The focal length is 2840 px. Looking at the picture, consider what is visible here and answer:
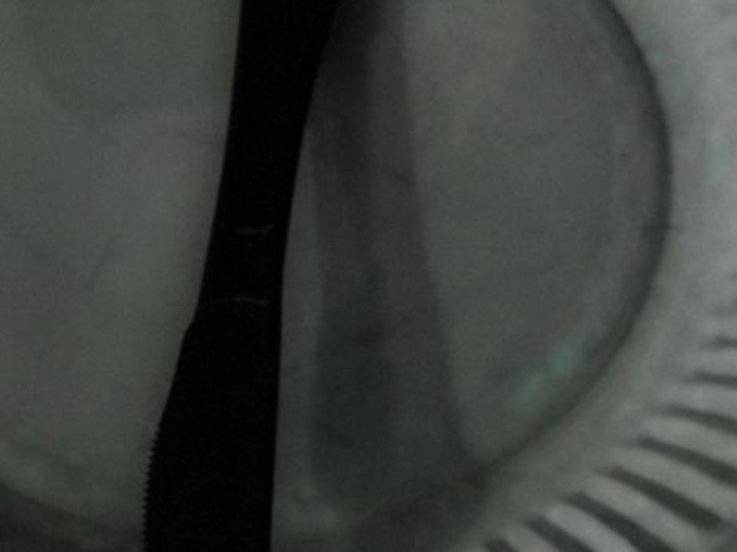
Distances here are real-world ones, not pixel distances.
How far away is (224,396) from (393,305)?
3.8 cm

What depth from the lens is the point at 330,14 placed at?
1.567 feet

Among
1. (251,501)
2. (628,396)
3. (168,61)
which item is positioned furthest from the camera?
(168,61)

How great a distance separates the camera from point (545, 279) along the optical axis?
457 mm

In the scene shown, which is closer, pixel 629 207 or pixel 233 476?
pixel 233 476

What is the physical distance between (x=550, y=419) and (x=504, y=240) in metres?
0.033

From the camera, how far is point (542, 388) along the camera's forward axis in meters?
0.446

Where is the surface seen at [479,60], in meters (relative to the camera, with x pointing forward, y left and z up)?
(0.481, -0.019, 0.037)

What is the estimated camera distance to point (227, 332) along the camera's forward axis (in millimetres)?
437

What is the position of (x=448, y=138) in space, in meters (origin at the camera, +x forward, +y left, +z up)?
(0.472, -0.013, 0.023)

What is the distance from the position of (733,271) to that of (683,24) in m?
0.052

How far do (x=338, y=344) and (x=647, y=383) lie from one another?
1.93 inches

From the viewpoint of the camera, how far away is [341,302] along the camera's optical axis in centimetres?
45.4

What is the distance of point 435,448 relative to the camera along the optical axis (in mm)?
440

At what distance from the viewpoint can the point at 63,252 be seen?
0.460 metres

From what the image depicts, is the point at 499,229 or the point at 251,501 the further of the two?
the point at 499,229

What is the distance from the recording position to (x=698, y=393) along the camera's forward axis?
438mm

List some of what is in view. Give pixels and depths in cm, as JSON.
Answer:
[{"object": "black knife", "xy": [185, 507], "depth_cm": 41.8}]
